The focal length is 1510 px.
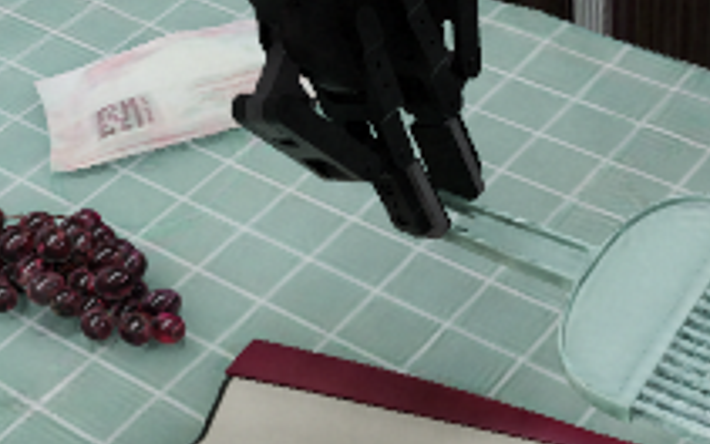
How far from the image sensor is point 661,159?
0.865 metres

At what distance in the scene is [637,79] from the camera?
924mm

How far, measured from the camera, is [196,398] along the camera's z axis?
2.542 ft

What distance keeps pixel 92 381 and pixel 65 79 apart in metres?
0.257

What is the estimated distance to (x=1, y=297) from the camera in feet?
2.718

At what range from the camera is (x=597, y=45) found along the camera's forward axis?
0.954m

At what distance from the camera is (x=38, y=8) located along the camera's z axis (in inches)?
41.67

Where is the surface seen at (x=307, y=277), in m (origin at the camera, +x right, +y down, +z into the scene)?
(-0.025, 0.030, 0.830)

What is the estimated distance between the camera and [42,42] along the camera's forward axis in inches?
40.47

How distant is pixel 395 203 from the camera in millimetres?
615

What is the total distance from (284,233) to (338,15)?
30.3 cm

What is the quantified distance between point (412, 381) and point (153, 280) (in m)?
0.179

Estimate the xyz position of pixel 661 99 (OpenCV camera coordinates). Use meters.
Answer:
(0.185, -0.075, 0.906)

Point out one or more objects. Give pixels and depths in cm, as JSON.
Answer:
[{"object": "light green utensil", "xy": [641, 334], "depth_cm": 57.3}]

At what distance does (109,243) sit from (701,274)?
35.4cm
